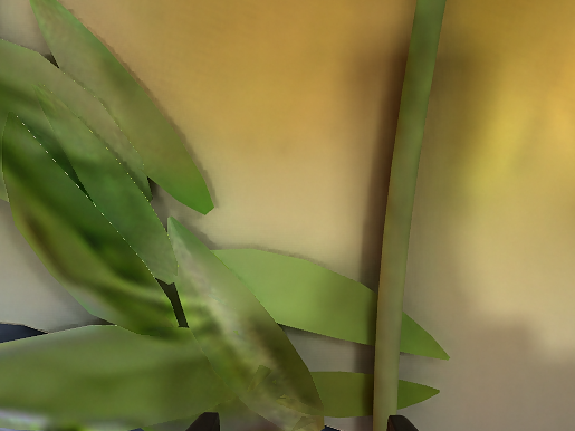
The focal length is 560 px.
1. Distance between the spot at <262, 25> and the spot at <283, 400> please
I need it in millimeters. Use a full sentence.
The distance from the spot at <262, 25> to the spot at <283, 400> is 90 millimeters.
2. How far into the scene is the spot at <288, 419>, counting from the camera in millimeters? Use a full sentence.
From the viewpoint of this photo, the spot at <288, 419> is 142 millimeters away.
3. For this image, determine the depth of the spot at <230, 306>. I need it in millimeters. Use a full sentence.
Along the camera's viewing axis, the spot at <230, 306> is 134 millimeters out.
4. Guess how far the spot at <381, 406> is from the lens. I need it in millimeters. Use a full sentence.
The camera sees the spot at <381, 406> at a depth of 135 millimeters.
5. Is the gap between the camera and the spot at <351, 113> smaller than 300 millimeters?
yes
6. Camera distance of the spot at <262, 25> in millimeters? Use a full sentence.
The spot at <262, 25> has a depth from the camera of 125 millimeters.
